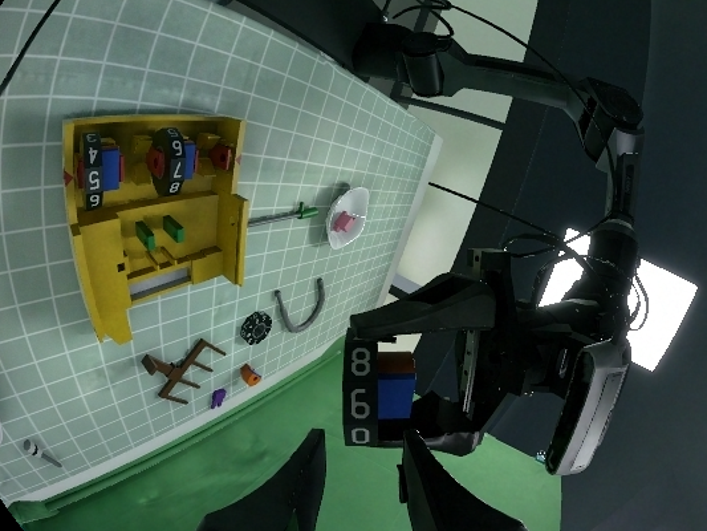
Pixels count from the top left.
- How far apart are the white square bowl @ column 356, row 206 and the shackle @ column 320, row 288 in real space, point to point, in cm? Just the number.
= 19.6
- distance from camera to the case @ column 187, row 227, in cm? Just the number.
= 32.0
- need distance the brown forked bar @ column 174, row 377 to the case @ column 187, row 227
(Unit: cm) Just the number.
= 24.9
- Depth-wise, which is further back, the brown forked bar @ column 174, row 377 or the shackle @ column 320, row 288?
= shackle
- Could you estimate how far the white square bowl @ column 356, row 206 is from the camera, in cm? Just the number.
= 63.7
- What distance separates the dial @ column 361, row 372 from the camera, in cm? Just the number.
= 13.3
